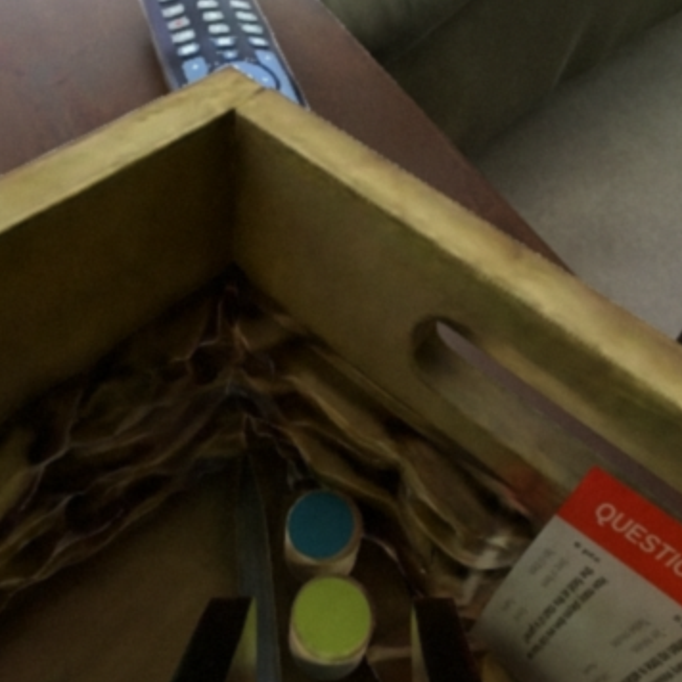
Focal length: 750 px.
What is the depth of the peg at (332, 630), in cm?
16.8
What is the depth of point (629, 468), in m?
0.231
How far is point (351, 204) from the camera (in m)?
0.127
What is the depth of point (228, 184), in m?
0.149
